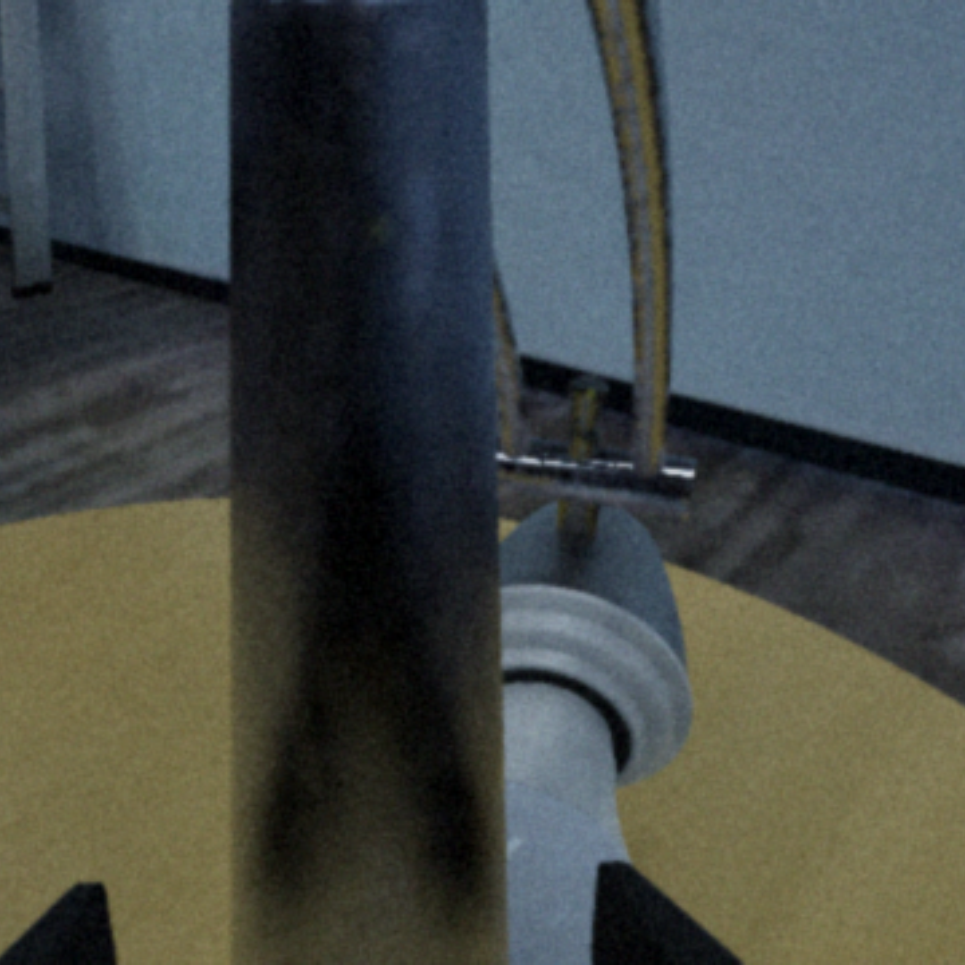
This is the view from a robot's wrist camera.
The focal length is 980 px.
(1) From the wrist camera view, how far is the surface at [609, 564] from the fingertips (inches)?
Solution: 4.7 inches
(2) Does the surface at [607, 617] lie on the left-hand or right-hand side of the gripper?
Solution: right
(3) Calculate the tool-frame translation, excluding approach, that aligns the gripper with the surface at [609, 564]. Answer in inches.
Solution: right 2.2 inches, then down 0.4 inches
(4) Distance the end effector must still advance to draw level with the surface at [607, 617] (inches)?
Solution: 3.5 inches
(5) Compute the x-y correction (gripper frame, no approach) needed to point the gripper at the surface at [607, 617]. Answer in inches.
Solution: right 2.0 inches, then down 0.6 inches
